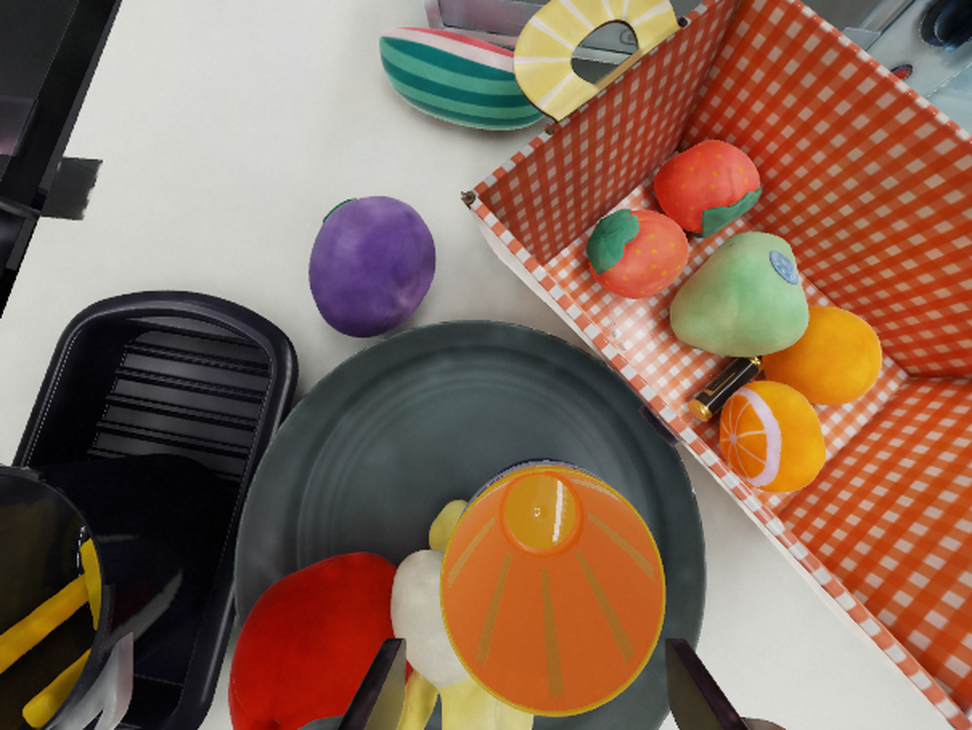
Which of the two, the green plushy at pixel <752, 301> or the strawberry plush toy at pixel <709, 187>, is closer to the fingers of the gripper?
the green plushy
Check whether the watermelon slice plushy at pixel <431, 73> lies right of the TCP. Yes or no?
no
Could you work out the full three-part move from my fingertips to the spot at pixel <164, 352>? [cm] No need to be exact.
left 25 centimeters; up 12 centimeters; forward 10 centimeters
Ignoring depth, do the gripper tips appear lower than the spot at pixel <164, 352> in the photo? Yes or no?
yes
